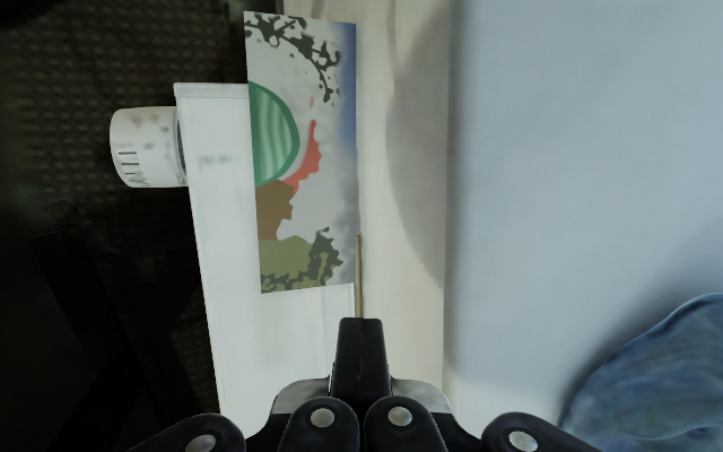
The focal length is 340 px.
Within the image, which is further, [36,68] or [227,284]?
[36,68]

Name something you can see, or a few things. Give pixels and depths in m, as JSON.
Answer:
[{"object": "picture card", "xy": [315, 206], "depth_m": 0.262}]

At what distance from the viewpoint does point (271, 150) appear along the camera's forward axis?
24.4 cm

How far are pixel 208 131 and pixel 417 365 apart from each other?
202 millimetres

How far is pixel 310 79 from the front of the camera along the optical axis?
9.53 inches

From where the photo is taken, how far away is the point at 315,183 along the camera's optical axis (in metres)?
0.26

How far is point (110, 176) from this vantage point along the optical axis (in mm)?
744

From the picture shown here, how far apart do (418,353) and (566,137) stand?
0.439ft

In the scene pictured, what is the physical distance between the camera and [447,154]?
0.11m

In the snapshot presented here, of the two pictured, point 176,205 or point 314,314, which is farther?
point 176,205

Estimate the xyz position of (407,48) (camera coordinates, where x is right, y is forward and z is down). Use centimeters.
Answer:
(2.3, 17.0, -8.9)

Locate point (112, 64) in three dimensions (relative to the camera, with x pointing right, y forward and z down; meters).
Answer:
(-0.518, 0.706, -0.335)

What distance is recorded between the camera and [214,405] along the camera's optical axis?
916 mm

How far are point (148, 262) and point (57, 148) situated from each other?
29.6cm

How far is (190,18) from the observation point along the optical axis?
28.67 inches

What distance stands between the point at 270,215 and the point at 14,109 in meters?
0.79

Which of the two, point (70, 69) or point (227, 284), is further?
point (70, 69)

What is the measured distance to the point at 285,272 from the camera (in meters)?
0.27
